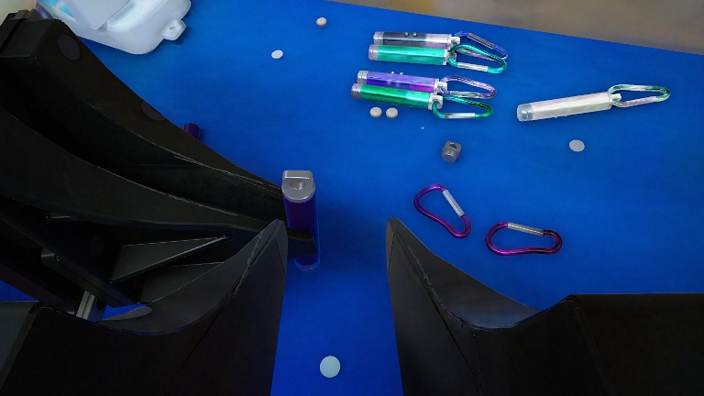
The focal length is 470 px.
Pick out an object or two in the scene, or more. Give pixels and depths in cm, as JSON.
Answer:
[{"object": "white mini flashlight", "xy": [574, 108], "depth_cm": 33.6}, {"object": "green carabiner", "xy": [500, 60], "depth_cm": 37.3}, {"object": "green mini flashlight", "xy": [415, 99], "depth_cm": 35.6}, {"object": "purple mini flashlight", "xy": [302, 223], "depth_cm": 18.6}, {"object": "purple carabiner clip", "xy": [454, 232], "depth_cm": 30.4}]

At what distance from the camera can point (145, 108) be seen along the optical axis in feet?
0.565

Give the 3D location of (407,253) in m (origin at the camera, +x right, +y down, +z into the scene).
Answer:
(0.013, 0.013, 0.111)

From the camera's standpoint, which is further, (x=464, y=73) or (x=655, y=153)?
(x=464, y=73)

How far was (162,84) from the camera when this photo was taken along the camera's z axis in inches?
16.28

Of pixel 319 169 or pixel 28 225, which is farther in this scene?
pixel 319 169

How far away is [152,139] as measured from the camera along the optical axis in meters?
0.170

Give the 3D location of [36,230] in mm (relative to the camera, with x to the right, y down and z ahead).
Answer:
(-98, 10, 144)

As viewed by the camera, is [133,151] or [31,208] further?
[133,151]

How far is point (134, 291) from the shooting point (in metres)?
0.193

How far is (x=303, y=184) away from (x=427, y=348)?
97mm

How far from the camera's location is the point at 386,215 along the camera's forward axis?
0.321m

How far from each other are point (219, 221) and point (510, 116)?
0.256m

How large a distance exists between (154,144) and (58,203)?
0.139 ft

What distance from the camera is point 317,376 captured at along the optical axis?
0.895 ft

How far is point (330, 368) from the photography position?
0.892ft

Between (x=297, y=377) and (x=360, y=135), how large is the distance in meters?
0.180

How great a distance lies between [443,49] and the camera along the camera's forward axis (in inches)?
14.89
